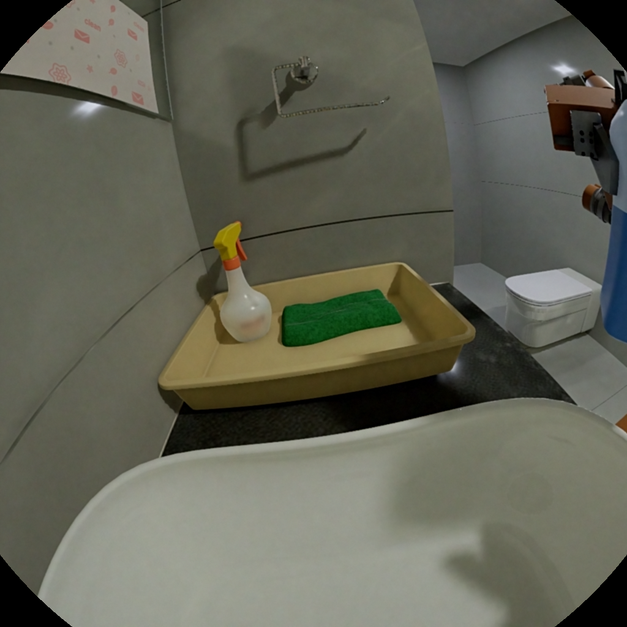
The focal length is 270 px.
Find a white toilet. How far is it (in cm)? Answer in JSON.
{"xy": [575, 315], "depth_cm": 112.2}
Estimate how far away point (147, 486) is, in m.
0.126
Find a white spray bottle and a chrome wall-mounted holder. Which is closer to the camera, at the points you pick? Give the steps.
White spray bottle: at (250, 307), depth: about 45.3 cm
Chrome wall-mounted holder: at (303, 69), depth: about 33.1 cm
Depths: 33.1 < 45.3
Closer: chrome wall-mounted holder
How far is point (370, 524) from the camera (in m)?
0.140
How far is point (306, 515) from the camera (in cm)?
14.4
